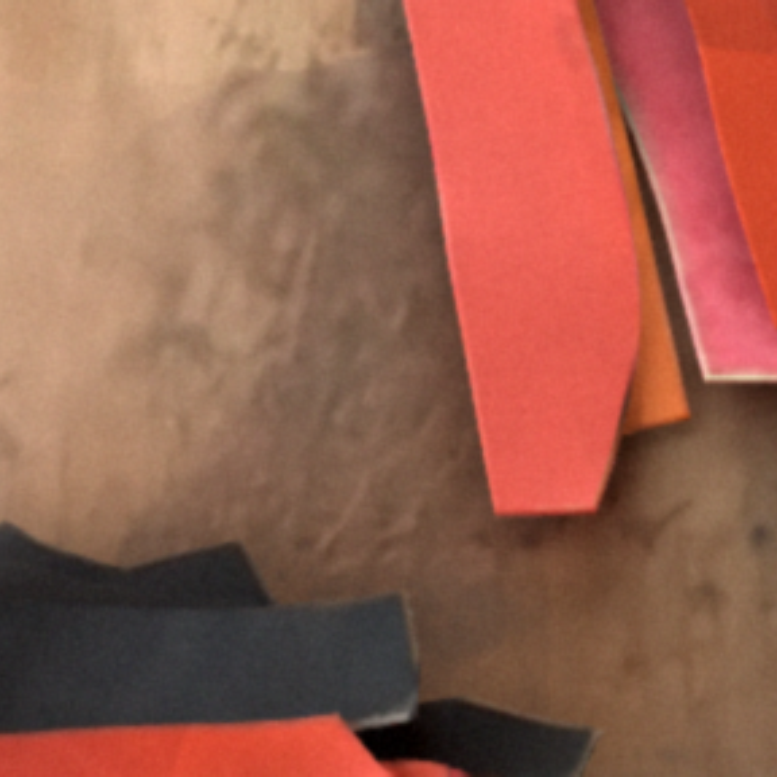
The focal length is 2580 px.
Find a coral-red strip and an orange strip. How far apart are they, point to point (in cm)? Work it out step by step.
Coral-red strip: pixel (503, 60), depth ≈ 52.6 cm
Orange strip: pixel (654, 411), depth ≈ 49.4 cm
Gap across the image ≈ 7.8 cm
Depth gap = 52.6 − 49.4 = 3.2 cm
Total distance = √(gap across the image² + depth gap²) = √(7.8² + 3.2²) = 8.4 cm
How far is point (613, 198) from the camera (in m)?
0.513
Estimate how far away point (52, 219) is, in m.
0.515
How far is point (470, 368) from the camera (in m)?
0.487
